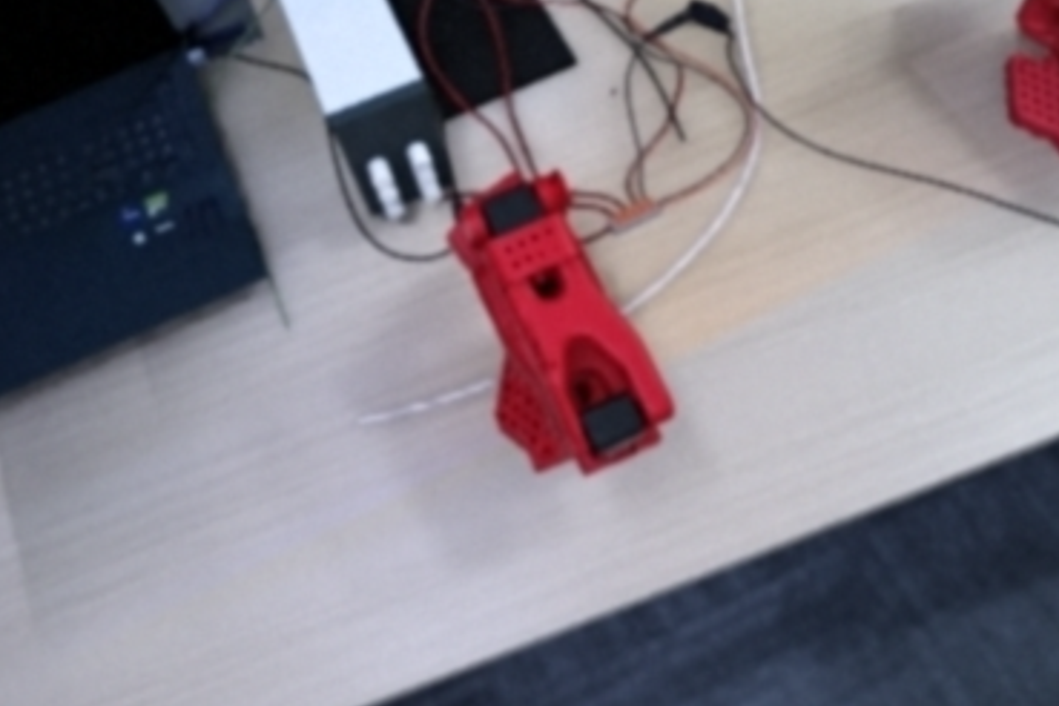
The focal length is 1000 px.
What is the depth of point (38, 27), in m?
0.834
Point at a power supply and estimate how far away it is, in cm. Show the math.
Pixel: (348, 24)
Edges: (310, 74), (401, 37)
Apparent size = √((401 - 310)² + (74 - 37)²) = 98 px
Real size ≈ 7.0 cm
Depth = focal length × real size / apparent size = 1000 × 7.0 / 98 = 71.4 cm
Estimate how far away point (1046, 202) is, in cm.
70.4
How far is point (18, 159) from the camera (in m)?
0.868
